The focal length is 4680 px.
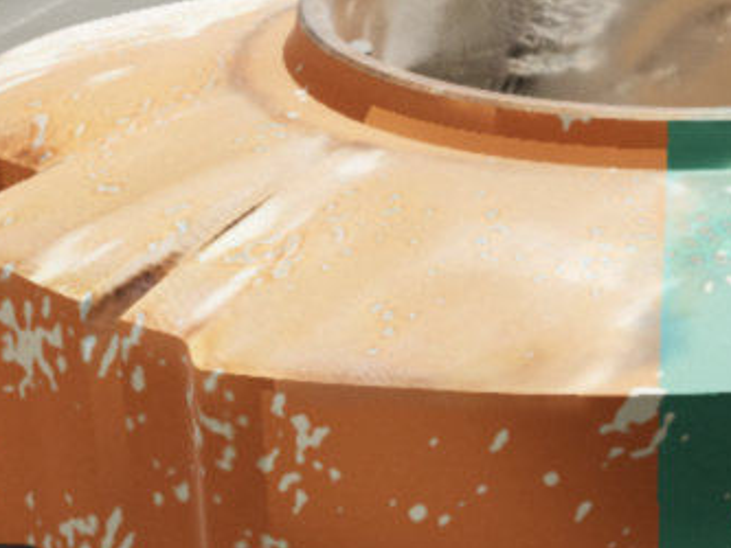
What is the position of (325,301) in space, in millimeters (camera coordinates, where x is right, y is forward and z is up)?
(-13, 1573, -9)

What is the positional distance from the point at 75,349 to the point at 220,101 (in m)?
0.131

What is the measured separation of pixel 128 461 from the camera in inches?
65.31

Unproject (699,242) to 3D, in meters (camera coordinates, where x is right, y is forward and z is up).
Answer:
(0.113, 1.580, 0.011)

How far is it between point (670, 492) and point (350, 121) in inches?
8.92

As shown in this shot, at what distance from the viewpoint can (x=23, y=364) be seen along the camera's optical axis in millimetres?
1675

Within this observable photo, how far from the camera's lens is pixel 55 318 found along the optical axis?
164.6 centimetres

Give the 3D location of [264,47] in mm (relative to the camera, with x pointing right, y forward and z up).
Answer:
(-38, 1777, 86)

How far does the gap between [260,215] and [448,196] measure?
6.9cm

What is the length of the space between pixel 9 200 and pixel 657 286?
0.873ft

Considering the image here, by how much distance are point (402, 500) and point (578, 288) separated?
0.306 ft

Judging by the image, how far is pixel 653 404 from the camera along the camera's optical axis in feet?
4.977

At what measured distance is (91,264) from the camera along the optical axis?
1648 mm

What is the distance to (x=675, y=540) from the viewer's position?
1535 millimetres

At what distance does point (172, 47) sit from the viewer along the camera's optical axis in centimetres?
180.1

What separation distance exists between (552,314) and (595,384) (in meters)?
0.039

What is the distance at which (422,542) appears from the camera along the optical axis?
60.85 inches

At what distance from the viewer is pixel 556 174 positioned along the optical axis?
162.4 cm
